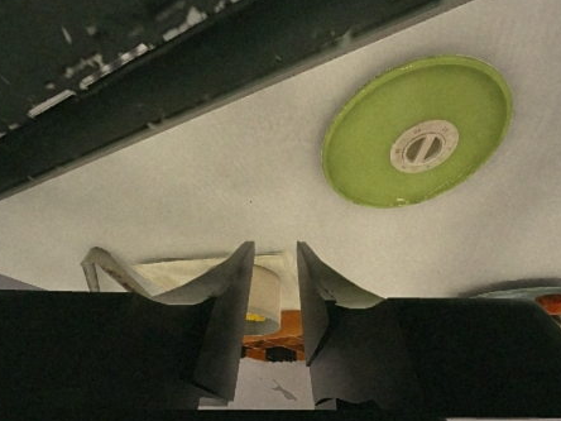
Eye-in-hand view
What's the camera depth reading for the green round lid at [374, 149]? 17.1 cm.
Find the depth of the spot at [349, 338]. 4.9 cm.
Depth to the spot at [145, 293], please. 41.0 cm.
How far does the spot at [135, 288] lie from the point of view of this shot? 38.2 cm.
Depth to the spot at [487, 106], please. 14.2 cm.
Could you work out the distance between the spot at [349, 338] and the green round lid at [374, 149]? 15.0 cm.
